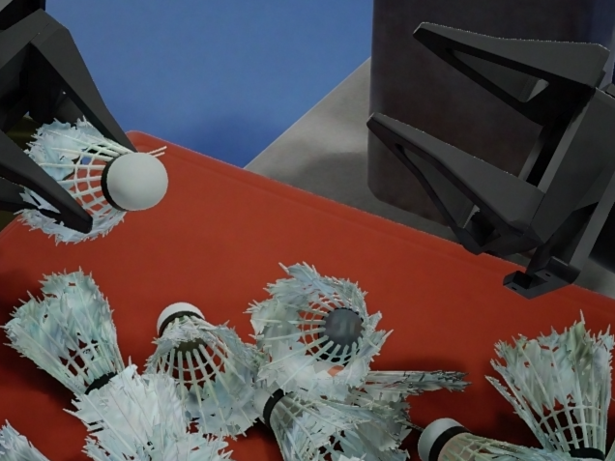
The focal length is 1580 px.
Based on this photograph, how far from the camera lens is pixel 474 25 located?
1.11 meters

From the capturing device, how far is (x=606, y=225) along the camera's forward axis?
2.146 feet

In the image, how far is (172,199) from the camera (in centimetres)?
94.1

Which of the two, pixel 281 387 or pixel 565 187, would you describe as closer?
pixel 565 187

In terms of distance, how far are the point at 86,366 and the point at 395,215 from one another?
22.32 inches

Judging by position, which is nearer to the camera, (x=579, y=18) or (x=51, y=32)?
(x=51, y=32)

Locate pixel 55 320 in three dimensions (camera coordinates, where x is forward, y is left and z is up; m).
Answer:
(0.801, 0.128, -0.046)

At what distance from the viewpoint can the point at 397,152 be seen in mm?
671

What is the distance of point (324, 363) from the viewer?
79.6cm

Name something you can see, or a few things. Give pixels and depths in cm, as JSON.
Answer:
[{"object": "white shuttlecock", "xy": [140, 182], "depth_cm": 69.9}]

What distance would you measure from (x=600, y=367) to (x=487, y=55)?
0.623 ft

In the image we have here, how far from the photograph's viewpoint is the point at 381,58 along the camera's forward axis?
3.843 ft

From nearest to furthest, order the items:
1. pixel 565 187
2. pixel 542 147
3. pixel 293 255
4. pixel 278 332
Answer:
pixel 565 187 → pixel 542 147 → pixel 278 332 → pixel 293 255

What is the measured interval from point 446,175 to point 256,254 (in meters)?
0.27

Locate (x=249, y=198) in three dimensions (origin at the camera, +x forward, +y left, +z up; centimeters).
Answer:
(94.2, 3.4, 1.9)

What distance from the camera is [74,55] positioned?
74.5 cm

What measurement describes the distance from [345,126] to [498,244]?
2.510 ft

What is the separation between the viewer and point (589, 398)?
76.1 centimetres
